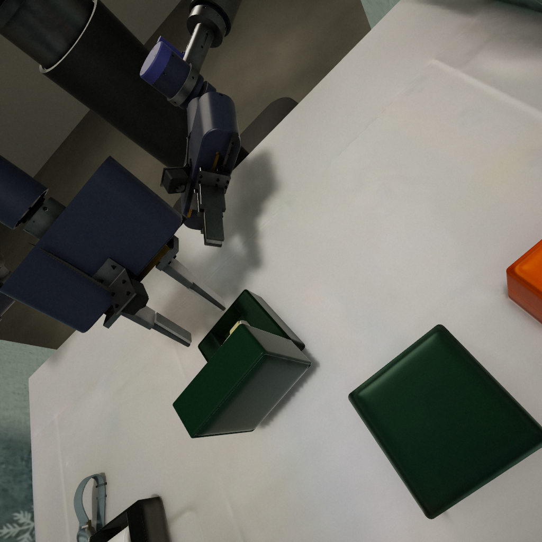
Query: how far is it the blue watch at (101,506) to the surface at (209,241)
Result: Approximately 43.1 centimetres.
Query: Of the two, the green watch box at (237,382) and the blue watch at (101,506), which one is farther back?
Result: The blue watch.
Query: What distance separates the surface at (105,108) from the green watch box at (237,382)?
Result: Approximately 59.8 centimetres.
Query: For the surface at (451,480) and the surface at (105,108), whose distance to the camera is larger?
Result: The surface at (105,108).
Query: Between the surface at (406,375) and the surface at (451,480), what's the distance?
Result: Approximately 7.7 centimetres.
